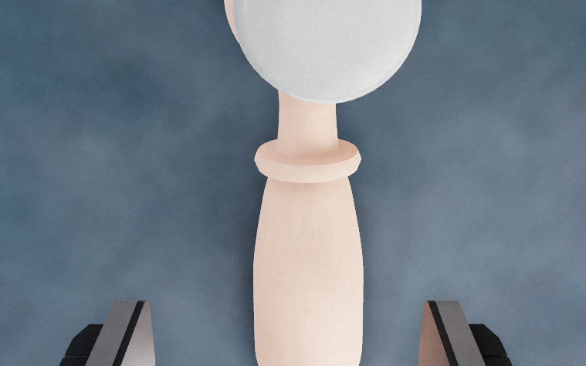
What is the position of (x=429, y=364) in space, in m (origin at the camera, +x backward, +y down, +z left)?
(-0.144, 0.038, -0.029)

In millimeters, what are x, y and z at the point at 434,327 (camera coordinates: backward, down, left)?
(-139, 30, -29)

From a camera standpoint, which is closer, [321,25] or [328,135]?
[321,25]

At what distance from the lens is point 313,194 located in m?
0.155

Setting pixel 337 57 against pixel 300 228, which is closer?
pixel 337 57

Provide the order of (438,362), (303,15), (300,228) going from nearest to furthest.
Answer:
(303,15), (438,362), (300,228)

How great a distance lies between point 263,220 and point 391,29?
6.1cm

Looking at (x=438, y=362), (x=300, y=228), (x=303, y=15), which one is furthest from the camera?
(x=300, y=228)

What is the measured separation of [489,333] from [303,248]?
4.4cm

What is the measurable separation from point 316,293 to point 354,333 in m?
0.018

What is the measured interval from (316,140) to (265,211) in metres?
0.021

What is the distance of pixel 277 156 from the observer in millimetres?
155

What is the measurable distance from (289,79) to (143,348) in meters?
0.066

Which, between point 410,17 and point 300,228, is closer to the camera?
point 410,17

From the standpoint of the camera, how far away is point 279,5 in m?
0.114

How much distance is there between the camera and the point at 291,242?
157 millimetres

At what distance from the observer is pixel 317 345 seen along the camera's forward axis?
0.164m

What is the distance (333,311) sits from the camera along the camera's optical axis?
0.162 meters

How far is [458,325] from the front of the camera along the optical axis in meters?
0.137

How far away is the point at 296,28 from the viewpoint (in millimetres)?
116

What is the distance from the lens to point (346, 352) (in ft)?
0.551

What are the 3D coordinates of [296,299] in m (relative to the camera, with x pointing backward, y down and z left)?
(-0.160, 0.027, -0.001)
